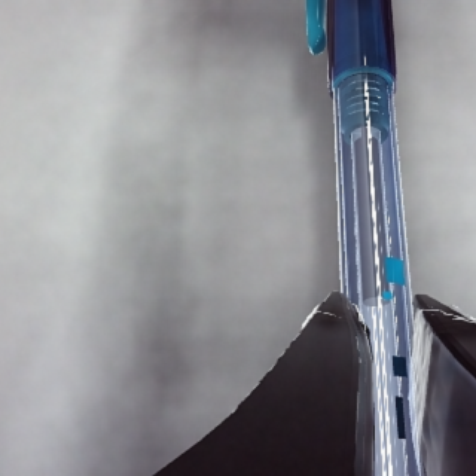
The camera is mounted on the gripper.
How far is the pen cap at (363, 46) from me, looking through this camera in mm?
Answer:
112 mm
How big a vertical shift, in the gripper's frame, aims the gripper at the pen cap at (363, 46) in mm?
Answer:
36 mm up
